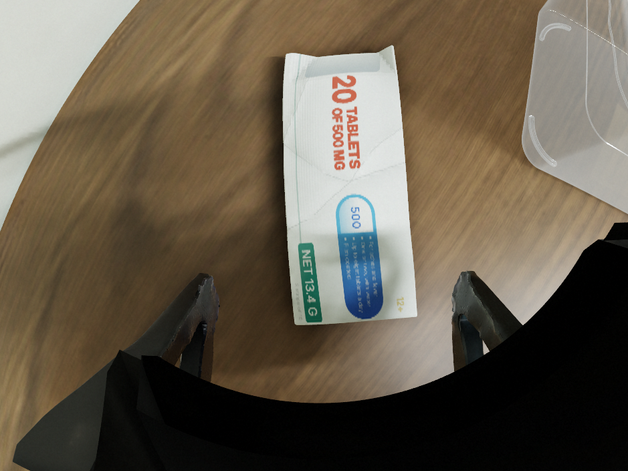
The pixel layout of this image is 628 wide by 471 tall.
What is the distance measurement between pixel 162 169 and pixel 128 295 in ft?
0.235

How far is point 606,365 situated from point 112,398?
24 millimetres

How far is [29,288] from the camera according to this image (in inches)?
7.30

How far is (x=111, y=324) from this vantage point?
182 mm

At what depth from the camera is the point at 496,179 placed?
0.169m

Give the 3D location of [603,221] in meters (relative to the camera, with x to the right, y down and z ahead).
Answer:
(0.171, -0.005, 0.165)

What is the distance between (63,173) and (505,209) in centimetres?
25.5

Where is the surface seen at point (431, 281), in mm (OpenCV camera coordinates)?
(58, 24, 172)

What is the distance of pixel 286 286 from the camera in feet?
0.577

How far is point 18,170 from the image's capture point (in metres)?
0.177

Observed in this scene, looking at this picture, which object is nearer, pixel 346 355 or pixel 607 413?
pixel 607 413

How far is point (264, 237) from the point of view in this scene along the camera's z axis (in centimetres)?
17.6

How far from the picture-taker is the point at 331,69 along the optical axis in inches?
5.97

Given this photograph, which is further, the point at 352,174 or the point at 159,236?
the point at 159,236

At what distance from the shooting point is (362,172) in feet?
0.471

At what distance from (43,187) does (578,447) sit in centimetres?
25.6

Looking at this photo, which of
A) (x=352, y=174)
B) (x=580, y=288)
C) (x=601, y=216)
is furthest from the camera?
(x=601, y=216)

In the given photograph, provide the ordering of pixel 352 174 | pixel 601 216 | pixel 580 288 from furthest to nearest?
pixel 601 216 → pixel 352 174 → pixel 580 288

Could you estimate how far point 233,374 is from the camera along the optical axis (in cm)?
17.8

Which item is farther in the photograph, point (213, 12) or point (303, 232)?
point (213, 12)

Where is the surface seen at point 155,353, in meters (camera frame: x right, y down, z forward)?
(-0.038, 0.029, 0.078)

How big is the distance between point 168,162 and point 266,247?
2.73 inches
